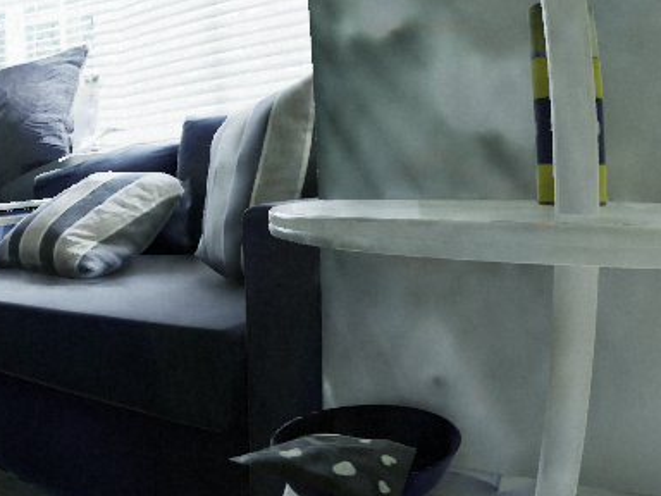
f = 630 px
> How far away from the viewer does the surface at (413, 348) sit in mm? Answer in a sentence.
I'd estimate 624 mm.
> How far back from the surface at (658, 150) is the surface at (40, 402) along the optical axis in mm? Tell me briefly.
639 mm more distance.
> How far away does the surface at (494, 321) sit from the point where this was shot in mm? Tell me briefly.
582 mm or so.
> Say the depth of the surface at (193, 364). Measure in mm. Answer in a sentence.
It's roughly 866 mm from the lens.
